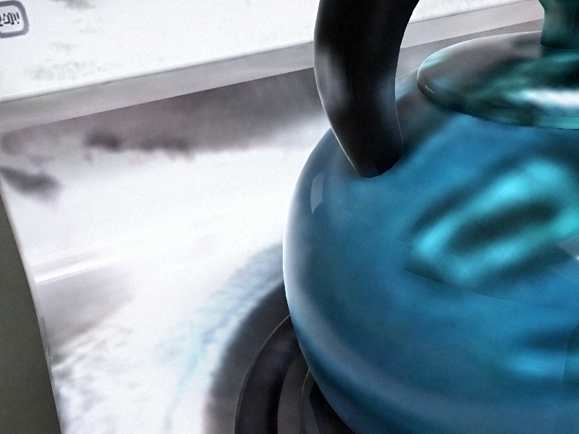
1. How far away from the viewer does the spot at x=13, y=187 sit?
Roughly 298 millimeters.
2. What's nearer the camera in this picture, the spot at x=134, y=349 or the spot at x=226, y=137?
The spot at x=134, y=349.
3. Report the depth value at the spot at x=404, y=25.
Roughly 161 millimeters.
